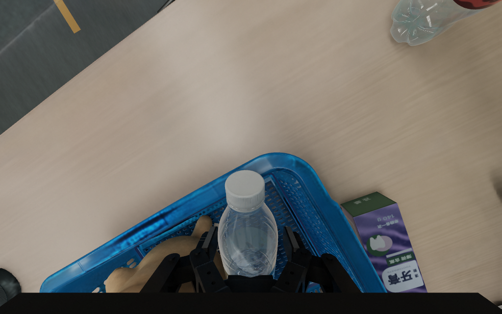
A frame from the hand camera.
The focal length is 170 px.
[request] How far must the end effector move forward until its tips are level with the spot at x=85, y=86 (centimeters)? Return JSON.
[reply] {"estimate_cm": 10.3}
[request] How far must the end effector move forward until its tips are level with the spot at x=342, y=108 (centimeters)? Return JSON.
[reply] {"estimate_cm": 7.2}
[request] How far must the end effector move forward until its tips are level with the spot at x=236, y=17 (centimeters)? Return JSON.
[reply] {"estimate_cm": 8.2}
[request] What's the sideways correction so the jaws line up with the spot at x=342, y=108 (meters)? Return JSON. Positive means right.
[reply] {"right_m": 0.127}
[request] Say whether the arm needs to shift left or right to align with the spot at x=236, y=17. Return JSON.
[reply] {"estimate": "left"}
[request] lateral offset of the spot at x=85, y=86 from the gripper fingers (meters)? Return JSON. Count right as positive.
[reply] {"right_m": -0.253}
